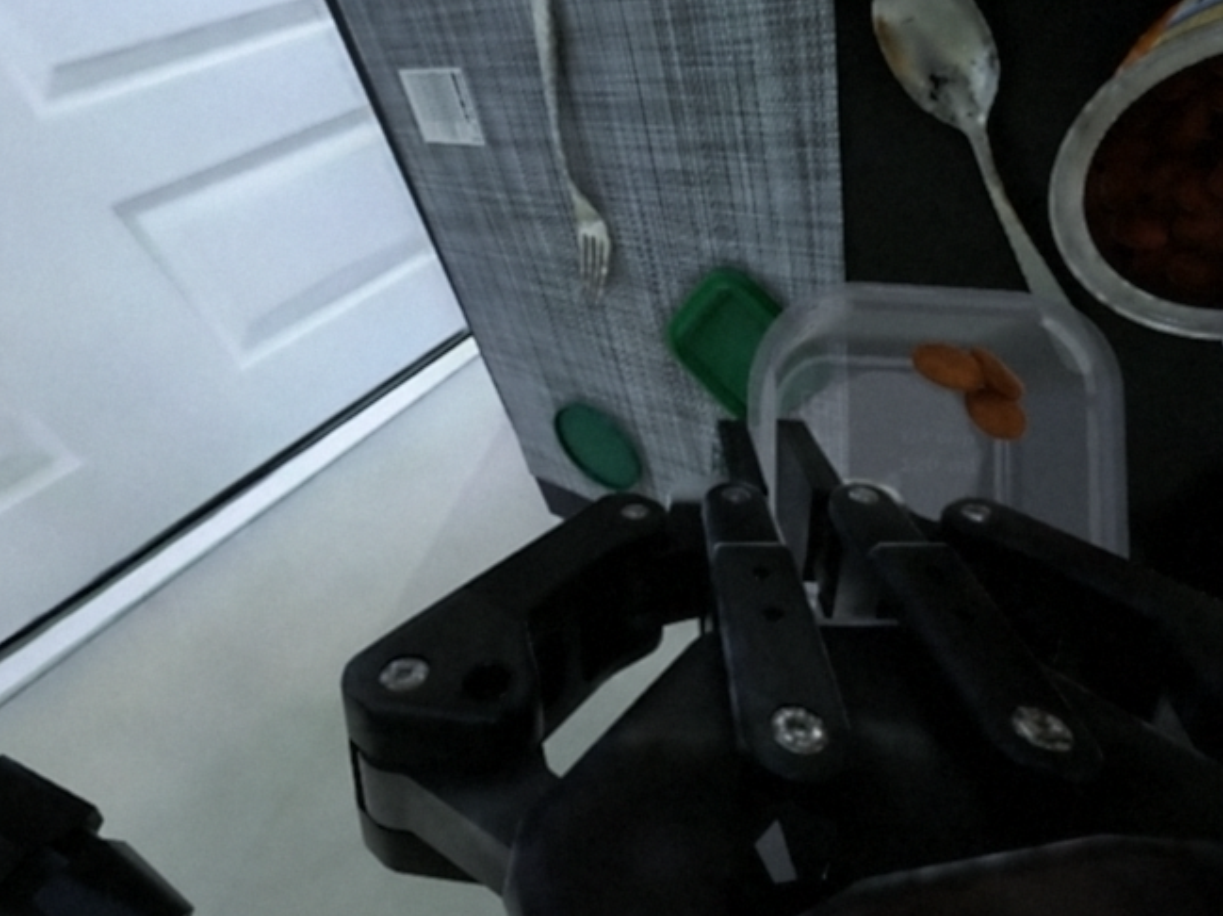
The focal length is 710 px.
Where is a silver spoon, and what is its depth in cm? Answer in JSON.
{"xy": [950, 85], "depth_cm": 26.1}
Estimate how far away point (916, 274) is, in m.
0.318
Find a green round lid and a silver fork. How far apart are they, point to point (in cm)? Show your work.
Green round lid: at (581, 441), depth ≈ 58.9 cm
Silver fork: at (585, 225), depth ≈ 42.5 cm
Gap in the image plane ≈ 13.8 cm
Depth gap = 58.9 − 42.5 = 16.4 cm
Distance = √(gap in the image plane² + depth gap²) = √(13.8² + 16.4²) = 21.4 cm
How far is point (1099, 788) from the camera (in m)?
0.074
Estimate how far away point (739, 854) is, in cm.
6.2
